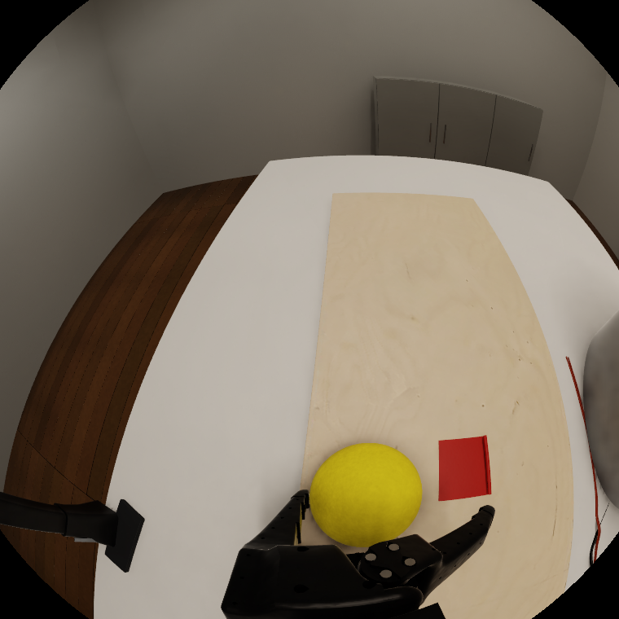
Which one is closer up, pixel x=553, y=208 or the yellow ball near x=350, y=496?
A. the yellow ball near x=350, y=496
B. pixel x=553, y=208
A.

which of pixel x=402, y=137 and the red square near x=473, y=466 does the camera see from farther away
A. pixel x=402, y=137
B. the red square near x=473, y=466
A.

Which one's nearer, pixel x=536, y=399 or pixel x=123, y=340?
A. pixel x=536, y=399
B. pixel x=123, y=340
A.

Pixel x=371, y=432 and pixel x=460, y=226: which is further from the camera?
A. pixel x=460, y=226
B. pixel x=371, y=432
A.

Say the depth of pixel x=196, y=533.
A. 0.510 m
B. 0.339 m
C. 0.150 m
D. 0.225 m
C.

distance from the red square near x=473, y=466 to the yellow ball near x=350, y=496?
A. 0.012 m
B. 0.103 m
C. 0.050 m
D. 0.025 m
B.

